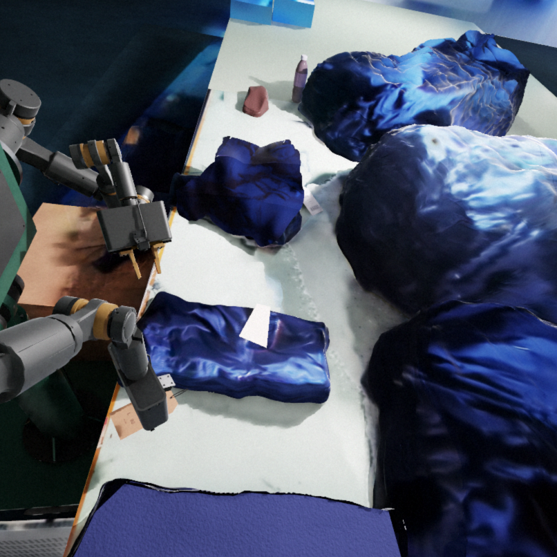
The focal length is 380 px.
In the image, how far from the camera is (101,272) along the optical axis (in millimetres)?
1406

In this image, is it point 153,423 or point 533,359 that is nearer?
point 153,423

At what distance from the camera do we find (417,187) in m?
1.089

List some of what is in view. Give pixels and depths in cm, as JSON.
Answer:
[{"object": "folded jacket", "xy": [295, 354], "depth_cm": 92.7}]

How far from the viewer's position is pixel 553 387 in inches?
31.13

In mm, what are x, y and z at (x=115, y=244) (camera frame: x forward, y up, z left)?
(844, 74, 355)

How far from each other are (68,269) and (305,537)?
1214 millimetres

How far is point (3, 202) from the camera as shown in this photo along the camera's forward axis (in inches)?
29.61

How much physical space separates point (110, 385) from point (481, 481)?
125.3 centimetres

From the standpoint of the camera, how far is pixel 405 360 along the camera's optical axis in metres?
0.908

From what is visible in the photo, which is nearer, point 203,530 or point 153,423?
point 203,530

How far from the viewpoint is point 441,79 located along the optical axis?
1.741 m

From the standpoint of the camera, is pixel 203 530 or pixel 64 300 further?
pixel 203 530

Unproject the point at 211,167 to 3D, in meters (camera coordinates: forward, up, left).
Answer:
(1.296, 0.370, 0.224)

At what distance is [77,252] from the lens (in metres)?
1.454

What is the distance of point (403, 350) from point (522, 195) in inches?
19.49

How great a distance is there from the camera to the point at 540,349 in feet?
2.807

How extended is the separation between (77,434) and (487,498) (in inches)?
48.40
